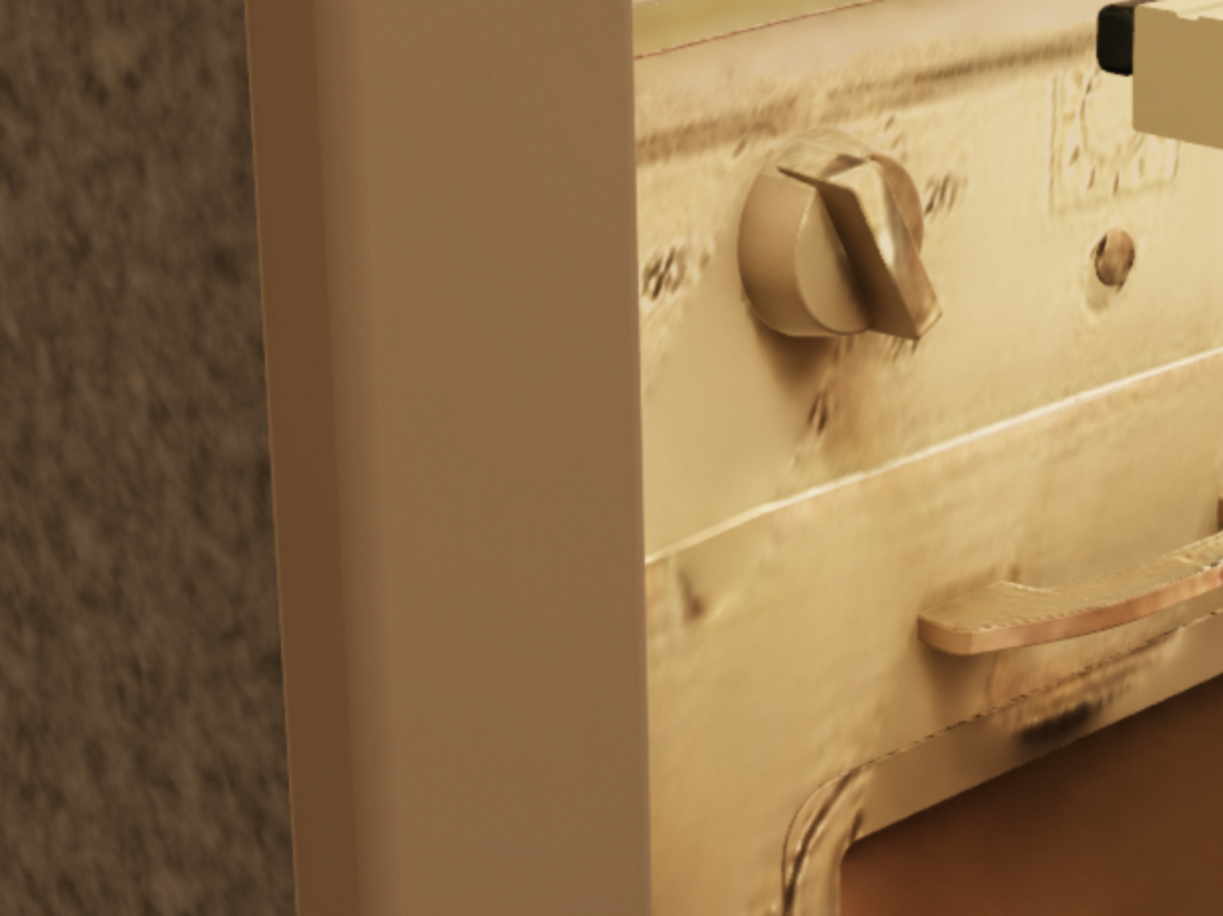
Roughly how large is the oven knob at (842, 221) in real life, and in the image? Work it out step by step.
True size ≈ 3.9 cm
Edge pixels: (837, 335), (847, 130)
Apparent size = √((847 − 837)² + (335 − 130)²) = 205 px
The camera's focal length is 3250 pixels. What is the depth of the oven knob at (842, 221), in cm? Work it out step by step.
Depth = focal length × true size ÷ apparent size = 3250 × 3.9 ÷ 205 = 61.8 cm
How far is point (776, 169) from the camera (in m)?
0.608
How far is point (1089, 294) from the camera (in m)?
0.691
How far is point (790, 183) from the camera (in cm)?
60.5
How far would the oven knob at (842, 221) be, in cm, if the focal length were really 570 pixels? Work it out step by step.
Depth = focal length × true size ÷ apparent size = 570 × 3.9 ÷ 205 = 10.8 cm
